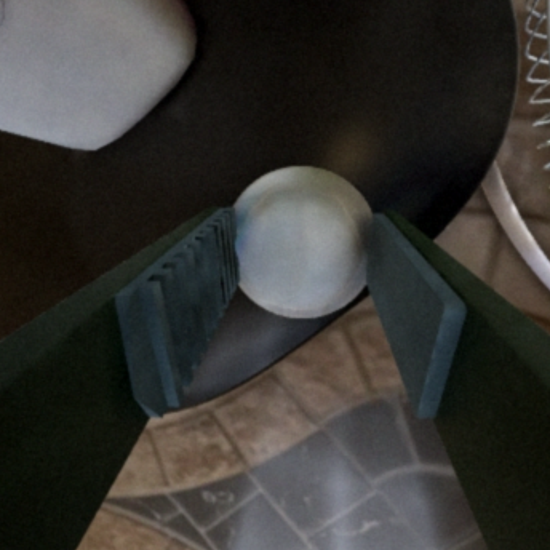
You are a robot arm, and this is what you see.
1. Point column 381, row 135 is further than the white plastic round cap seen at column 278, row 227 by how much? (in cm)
3.9cm.
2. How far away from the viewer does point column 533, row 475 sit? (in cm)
2.5cm.
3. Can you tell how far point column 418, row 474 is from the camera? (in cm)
18.7cm.
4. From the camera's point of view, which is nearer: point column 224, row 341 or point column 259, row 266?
Point column 259, row 266.
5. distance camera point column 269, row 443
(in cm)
20.5cm.
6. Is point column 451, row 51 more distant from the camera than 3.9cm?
Yes.
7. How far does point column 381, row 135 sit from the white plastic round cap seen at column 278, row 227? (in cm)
8.0cm.
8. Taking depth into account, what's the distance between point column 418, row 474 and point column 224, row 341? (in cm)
16.1cm.
